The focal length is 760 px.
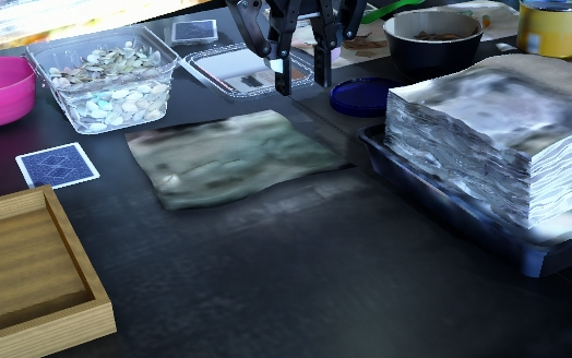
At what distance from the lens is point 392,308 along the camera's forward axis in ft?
1.721

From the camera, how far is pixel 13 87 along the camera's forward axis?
2.639 ft

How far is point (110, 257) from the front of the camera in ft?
1.953

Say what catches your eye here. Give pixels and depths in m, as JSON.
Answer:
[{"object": "napkin", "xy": [274, 151], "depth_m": 0.739}]

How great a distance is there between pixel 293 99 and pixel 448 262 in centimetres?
34.7

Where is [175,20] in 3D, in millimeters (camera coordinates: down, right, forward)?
(-241, -168, 1154)

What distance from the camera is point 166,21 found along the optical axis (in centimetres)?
115.1

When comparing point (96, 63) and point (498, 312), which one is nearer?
point (498, 312)

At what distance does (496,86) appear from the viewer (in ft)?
2.084

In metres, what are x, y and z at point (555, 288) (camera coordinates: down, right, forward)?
(0.077, 0.189, 0.536)

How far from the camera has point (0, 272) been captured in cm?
56.9

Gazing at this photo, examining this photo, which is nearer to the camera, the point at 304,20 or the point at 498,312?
the point at 498,312

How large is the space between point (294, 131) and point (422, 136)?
178 mm

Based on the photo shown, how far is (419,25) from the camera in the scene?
0.915 meters

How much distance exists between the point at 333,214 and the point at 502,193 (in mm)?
141

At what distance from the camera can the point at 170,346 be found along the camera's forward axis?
0.500m

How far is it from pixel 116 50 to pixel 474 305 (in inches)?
22.18
